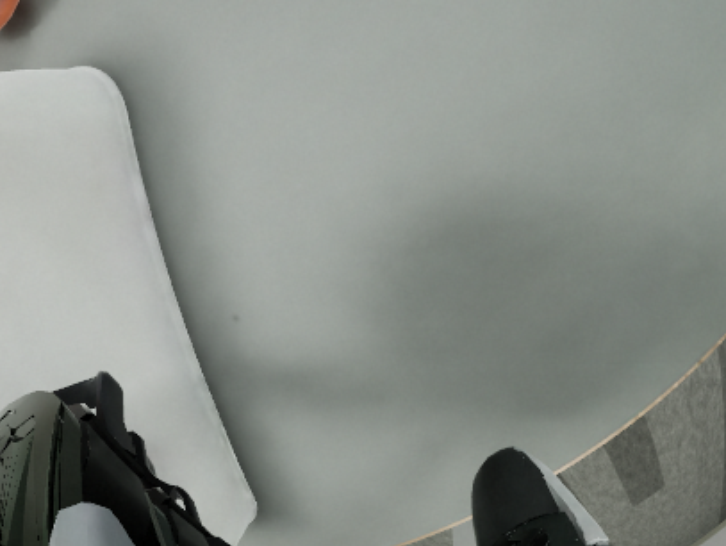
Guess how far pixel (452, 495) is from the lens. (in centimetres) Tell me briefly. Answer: That's 15.5 cm.
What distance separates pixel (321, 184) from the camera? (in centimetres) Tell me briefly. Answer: That's 11.4 cm.
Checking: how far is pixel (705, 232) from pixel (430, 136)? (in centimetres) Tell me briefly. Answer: The distance is about 12.5 cm.
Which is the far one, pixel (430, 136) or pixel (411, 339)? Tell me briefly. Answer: Pixel (411, 339) sits farther back.
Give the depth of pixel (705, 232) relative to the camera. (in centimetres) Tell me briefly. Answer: Pixel (705, 232) sits about 10.1 cm away.
